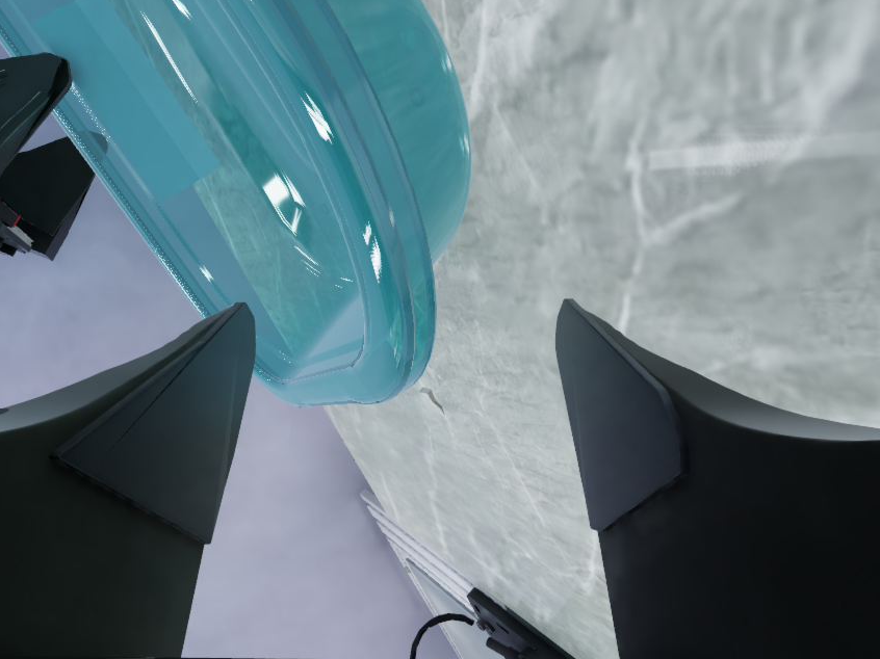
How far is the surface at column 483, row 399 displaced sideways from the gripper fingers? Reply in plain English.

Best guess: 0.04 metres right.

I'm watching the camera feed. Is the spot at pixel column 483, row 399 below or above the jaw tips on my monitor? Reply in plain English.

In the picture, the spot at pixel column 483, row 399 is below the jaw tips.

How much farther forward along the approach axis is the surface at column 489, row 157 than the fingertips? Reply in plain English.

0.06 metres forward.

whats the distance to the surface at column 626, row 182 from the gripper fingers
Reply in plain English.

About 0.07 metres straight-line.

